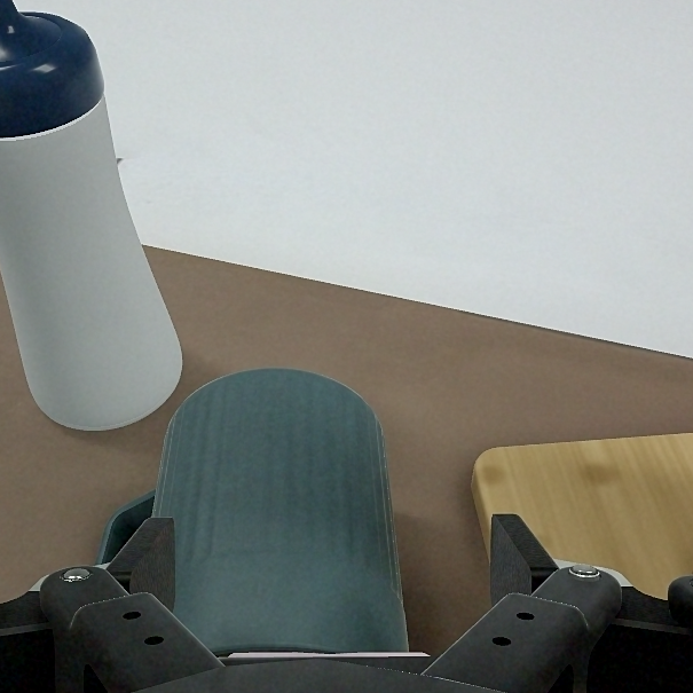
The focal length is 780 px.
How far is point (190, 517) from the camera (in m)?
0.224
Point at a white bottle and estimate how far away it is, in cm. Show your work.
Position in the image: (93, 284)
Endpoints: (4, 285), (140, 244)
Apparent size = √((140 − 4)² + (285 − 244)²) = 142 px
Real size ≈ 5.4 cm
Distance from the camera = focal length × real size / apparent size = 780 × 5.4 / 142 = 29.7 cm
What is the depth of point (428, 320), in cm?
39.3
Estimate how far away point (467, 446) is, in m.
0.335
